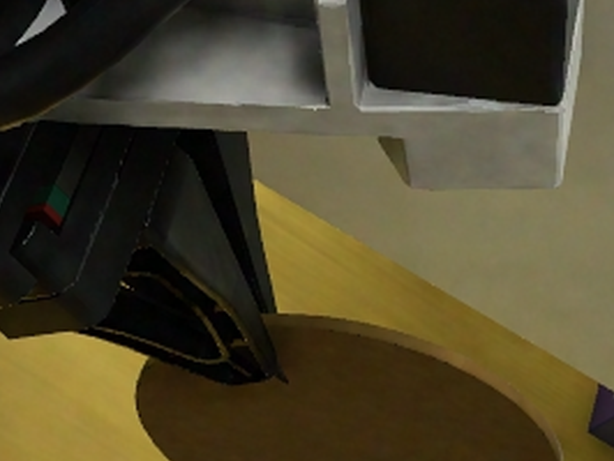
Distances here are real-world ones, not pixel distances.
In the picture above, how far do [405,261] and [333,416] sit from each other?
0.20 meters

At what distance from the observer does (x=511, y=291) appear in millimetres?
527

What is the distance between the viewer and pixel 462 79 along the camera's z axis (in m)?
0.22

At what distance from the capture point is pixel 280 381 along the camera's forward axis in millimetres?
328

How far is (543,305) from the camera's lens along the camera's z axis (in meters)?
0.53

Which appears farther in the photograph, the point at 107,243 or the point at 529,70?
the point at 107,243

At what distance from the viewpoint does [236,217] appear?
0.29 meters

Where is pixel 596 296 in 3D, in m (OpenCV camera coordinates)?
(0.100, 0.023, 0.514)

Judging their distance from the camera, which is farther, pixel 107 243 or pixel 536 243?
pixel 536 243

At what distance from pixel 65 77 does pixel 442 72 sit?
0.176 ft

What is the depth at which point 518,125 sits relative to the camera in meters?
0.22

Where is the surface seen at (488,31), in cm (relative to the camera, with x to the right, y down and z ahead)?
(2.5, -2.8, 20.7)

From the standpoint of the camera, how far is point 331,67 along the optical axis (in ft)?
0.70

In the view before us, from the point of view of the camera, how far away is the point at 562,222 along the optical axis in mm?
489

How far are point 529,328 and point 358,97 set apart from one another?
1.094ft

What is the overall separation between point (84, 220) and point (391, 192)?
10.90 inches
